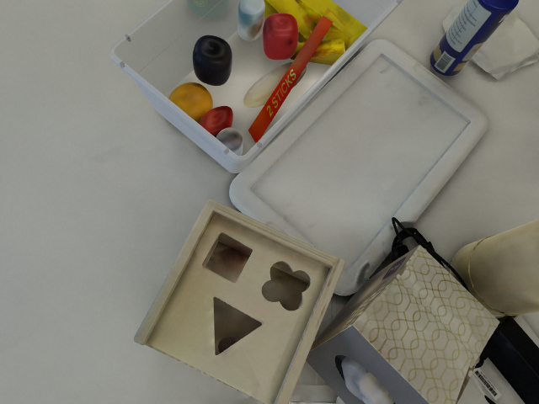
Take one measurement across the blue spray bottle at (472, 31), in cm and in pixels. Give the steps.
Physical size: about 5.0 cm
Edges: (455, 17), (485, 42)
Size in pixels = sqrt((485 - 455)^2 + (42 - 17)^2) = 39 px
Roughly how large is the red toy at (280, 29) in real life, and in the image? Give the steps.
Physical size: about 5.9 cm
Edges: (280, 13), (280, 59)
Size in pixels = 59 - 13 = 46 px
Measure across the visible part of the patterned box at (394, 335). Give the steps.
Physical size: about 14.3 cm
Edges: (353, 295), (459, 398)
Size in pixels = sqrt((459 - 353)^2 + (398 - 295)^2) = 148 px
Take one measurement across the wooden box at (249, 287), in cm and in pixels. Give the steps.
Physical size: about 13.8 cm
Edges: (208, 376), (277, 230)
Size in pixels = sqrt((277 - 208)^2 + (376 - 230)^2) = 161 px
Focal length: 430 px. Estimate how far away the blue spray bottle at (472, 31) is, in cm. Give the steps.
Distance = focal length * physical size / size in pixels = 430 * 5.0 / 39 = 55.1 cm
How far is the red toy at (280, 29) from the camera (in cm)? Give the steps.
Distance = focal length * physical size / size in pixels = 430 * 5.9 / 46 = 55.2 cm
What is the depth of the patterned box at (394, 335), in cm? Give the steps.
Distance = focal length * physical size / size in pixels = 430 * 14.3 / 148 = 41.5 cm
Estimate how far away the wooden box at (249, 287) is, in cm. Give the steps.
Distance = focal length * physical size / size in pixels = 430 * 13.8 / 161 = 36.9 cm
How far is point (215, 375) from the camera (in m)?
0.363
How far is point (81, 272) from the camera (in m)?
0.505
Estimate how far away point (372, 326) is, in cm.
36.9
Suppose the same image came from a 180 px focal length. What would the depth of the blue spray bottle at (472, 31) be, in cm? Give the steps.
Distance = focal length * physical size / size in pixels = 180 * 5.0 / 39 = 23.1 cm
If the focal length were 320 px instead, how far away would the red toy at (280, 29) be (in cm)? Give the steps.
Distance = focal length * physical size / size in pixels = 320 * 5.9 / 46 = 41.0 cm
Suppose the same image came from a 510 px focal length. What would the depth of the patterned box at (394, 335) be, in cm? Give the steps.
Distance = focal length * physical size / size in pixels = 510 * 14.3 / 148 = 49.3 cm
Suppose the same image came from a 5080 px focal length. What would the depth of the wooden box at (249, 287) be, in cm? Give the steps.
Distance = focal length * physical size / size in pixels = 5080 * 13.8 / 161 = 435.4 cm
